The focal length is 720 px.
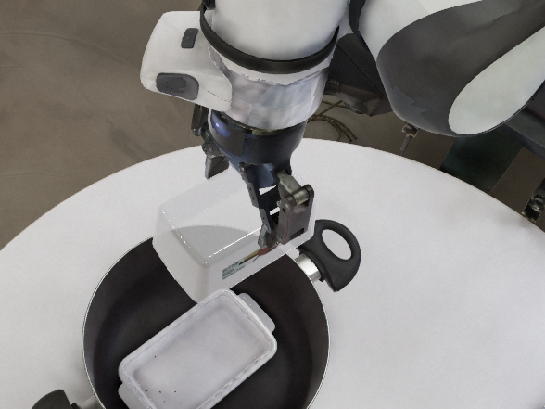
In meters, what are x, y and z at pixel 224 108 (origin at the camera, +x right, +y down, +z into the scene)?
(-0.034, -0.067, 0.503)

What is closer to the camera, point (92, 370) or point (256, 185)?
point (256, 185)

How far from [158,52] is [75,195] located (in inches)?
17.26

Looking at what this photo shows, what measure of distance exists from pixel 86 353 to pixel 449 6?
0.491 m

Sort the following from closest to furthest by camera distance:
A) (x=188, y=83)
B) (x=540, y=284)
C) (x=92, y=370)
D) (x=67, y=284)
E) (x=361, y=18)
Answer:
1. (x=361, y=18)
2. (x=188, y=83)
3. (x=92, y=370)
4. (x=67, y=284)
5. (x=540, y=284)

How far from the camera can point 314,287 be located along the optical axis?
757 millimetres

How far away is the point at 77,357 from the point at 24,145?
1098 mm

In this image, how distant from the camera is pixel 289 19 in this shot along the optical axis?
16.85 inches

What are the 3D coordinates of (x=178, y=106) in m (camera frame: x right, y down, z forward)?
(-0.248, -0.259, 1.897)

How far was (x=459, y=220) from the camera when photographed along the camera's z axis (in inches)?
37.69

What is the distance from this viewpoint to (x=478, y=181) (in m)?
1.136

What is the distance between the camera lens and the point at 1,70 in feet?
6.162

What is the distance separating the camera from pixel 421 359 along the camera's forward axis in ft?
2.780

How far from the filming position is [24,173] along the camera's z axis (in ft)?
5.669

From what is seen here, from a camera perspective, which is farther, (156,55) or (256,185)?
(256,185)

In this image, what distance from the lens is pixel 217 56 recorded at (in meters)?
0.480

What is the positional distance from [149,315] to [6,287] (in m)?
0.167
